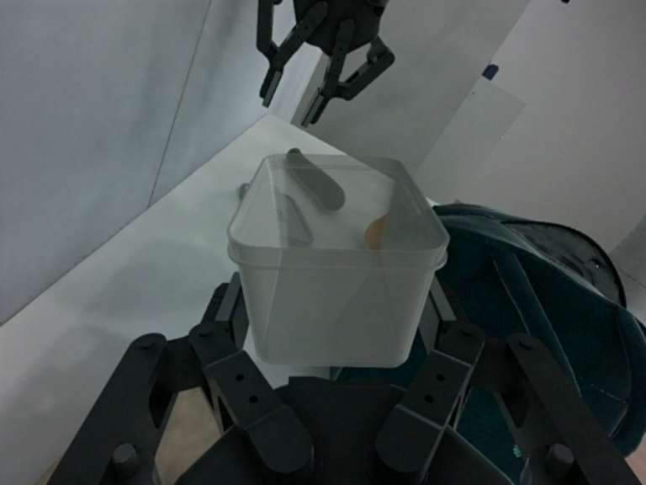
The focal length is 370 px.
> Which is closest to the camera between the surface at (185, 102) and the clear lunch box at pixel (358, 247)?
clear lunch box at pixel (358, 247)
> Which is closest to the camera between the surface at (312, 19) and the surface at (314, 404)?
surface at (314, 404)
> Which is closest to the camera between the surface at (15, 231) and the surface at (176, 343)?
surface at (176, 343)
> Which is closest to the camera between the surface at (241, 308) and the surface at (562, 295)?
surface at (241, 308)
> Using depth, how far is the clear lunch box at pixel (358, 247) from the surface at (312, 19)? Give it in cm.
20.4
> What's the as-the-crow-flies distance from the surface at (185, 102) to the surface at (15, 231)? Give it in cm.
20.7
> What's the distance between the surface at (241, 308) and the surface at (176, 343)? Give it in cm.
2.9
